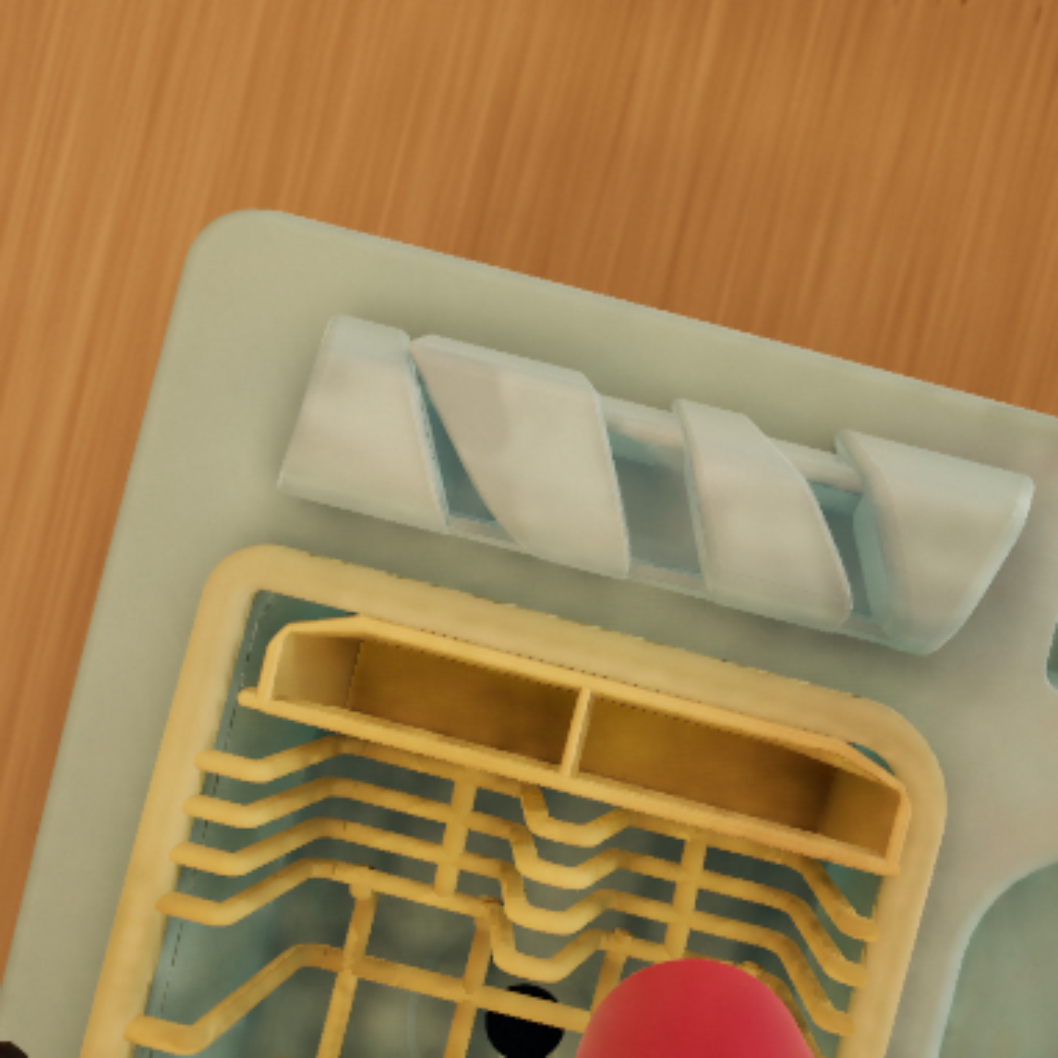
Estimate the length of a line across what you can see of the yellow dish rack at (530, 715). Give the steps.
Actual span ≈ 13.1 cm
Edge pixels: (147, 792), (902, 986)
Span in pixels = √((902 − 147)² + (986 − 792)²) = 780 px
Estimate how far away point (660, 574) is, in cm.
21.5
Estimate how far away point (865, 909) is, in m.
0.236
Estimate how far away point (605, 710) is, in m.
0.253
